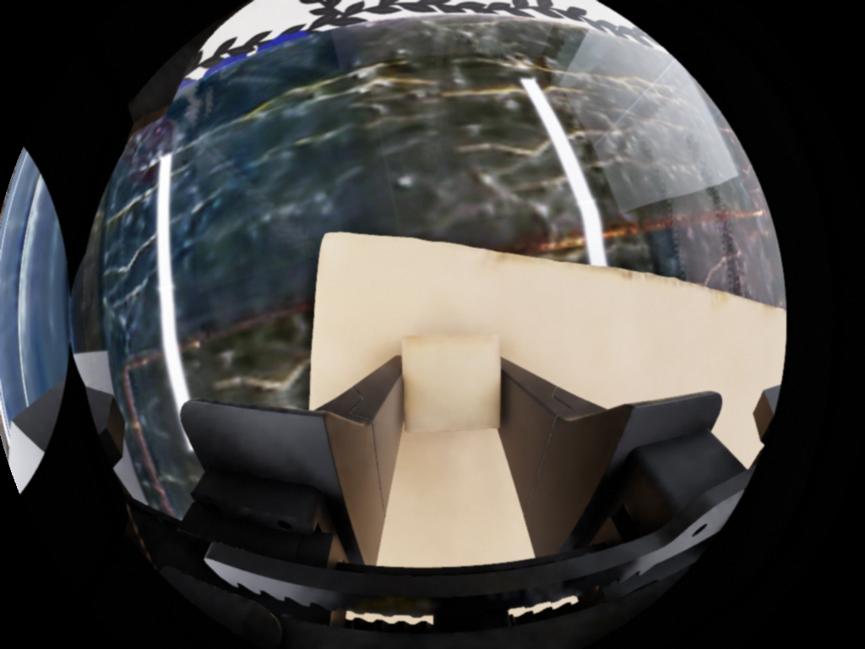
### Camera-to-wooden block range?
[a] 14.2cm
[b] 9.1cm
b

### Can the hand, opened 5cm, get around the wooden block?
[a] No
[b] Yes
b

